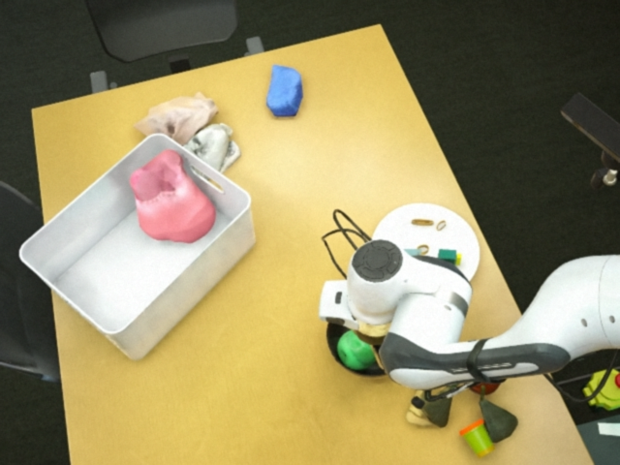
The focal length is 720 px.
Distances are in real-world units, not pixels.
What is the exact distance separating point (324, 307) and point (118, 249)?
622 millimetres

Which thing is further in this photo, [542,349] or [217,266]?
[217,266]

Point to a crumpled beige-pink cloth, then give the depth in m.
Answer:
[186,109], 1.644 m

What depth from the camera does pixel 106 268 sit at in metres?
1.530

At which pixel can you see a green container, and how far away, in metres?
(480, 443), 1.272 metres

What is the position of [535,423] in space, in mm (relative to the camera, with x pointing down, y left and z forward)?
(353, -415, 1323)

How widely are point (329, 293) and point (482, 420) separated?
0.408 meters

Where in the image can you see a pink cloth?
(189, 220)

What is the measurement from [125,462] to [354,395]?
0.441m

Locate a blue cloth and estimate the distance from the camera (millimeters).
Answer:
(277, 98), 1734 millimeters

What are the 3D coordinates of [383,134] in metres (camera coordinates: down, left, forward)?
(-0.231, -0.172, 1.686)

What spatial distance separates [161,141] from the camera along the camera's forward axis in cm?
153.0

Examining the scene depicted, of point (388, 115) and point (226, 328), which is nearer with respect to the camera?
point (226, 328)

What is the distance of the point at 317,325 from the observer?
1.445 meters

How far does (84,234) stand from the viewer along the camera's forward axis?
4.964 feet

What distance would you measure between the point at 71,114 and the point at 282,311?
29.84 inches

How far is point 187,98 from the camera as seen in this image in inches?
67.53

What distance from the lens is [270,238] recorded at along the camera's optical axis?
155.4 cm

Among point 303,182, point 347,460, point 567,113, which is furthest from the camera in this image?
point 303,182

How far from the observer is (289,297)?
147.9 cm

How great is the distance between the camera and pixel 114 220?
156.6cm
